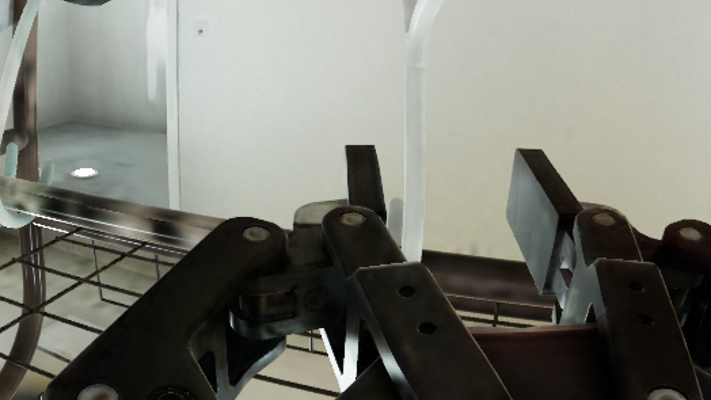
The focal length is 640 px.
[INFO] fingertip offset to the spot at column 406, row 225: 0.1 inches left / 1.4 inches down / 1.5 inches forward.
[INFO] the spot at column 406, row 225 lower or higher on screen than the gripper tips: Lower.
